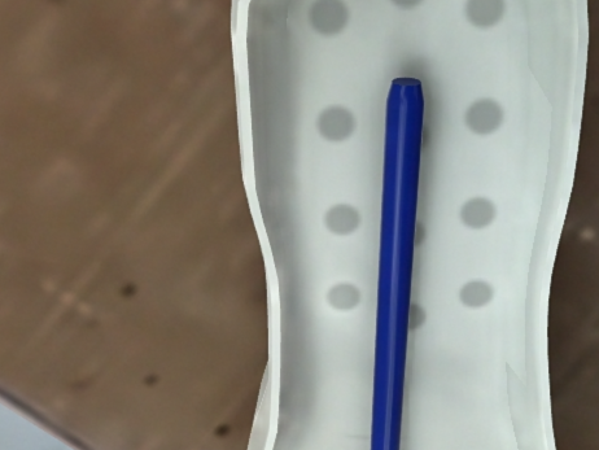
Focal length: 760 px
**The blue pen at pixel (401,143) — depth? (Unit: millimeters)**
157 mm

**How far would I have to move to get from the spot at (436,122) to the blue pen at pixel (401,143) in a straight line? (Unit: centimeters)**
1.1 cm

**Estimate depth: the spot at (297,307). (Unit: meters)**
0.182 m

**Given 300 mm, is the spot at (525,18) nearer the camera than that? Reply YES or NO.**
YES

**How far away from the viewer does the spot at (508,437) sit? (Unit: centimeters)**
20.1 cm

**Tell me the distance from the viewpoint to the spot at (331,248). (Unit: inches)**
7.0 in

